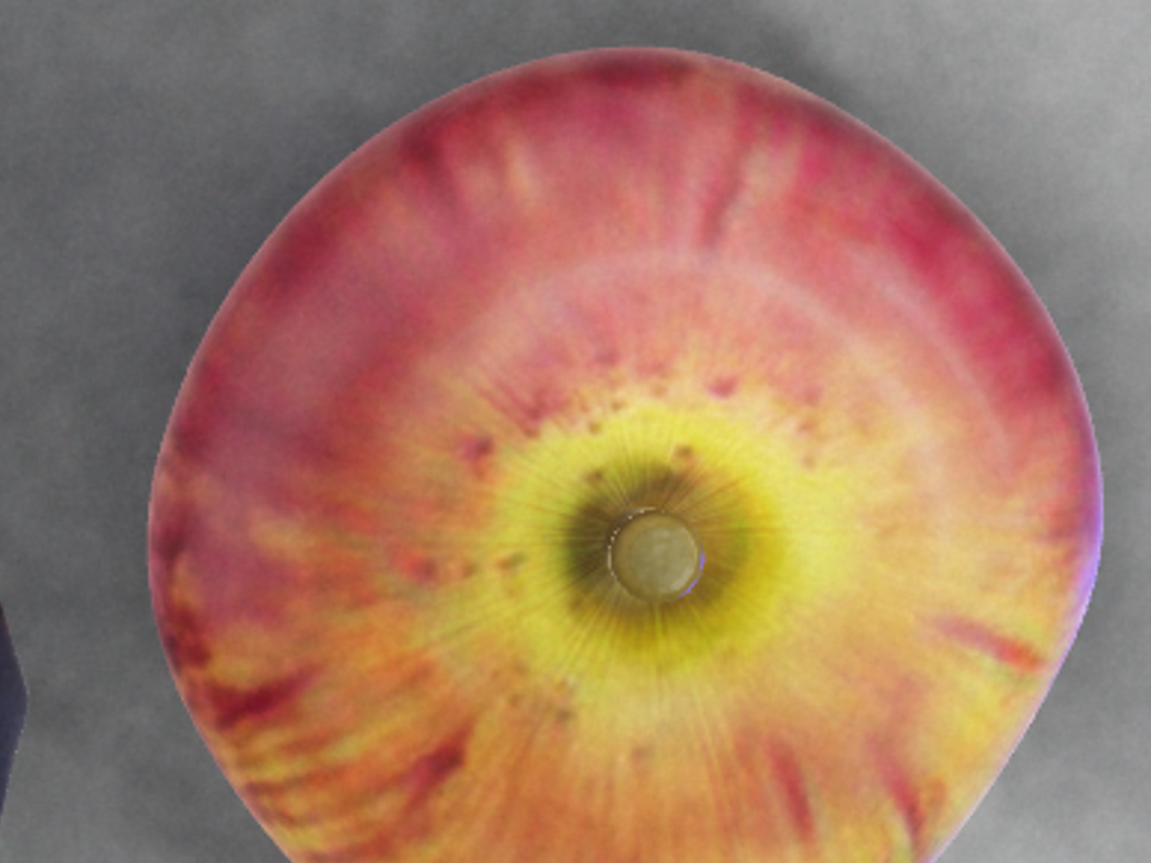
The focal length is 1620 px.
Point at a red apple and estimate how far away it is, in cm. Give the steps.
Pixel: (576, 505)
Edge pixels: (269, 237), (967, 818)
Size in pixels = √((967 - 269)² + (818 - 237)²) = 908 px
Real size ≈ 6.0 cm
Distance = focal length · real size / size in pixels = 1620 · 6.0 / 908 = 10.7 cm
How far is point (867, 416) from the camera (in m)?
0.10
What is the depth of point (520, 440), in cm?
10.5
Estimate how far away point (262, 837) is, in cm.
16.6
